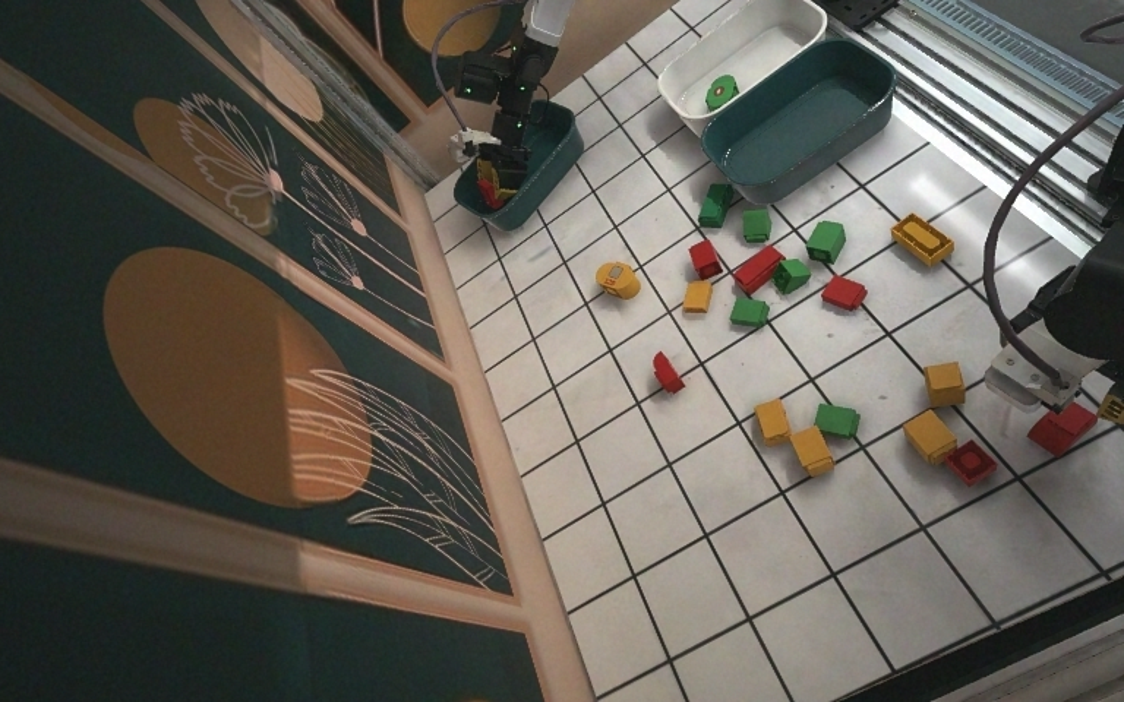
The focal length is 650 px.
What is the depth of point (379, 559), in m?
0.553
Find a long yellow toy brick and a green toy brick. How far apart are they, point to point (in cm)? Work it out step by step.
Long yellow toy brick: pixel (915, 240), depth: about 76.9 cm
Green toy brick: pixel (830, 236), depth: about 81.1 cm
Difference across the image: about 8.4 cm
Depth difference = 81.1 - 76.9 = 4.2 cm
Distance = sqrt(difference across the image^2 + depth difference^2) = sqrt(8.4^2 + 4.2^2) = 9.4 cm
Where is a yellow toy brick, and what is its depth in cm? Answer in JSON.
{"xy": [934, 452], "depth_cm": 65.2}
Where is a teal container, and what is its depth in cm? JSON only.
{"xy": [820, 133], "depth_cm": 92.0}
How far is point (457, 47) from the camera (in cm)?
121.1
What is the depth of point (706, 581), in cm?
73.2
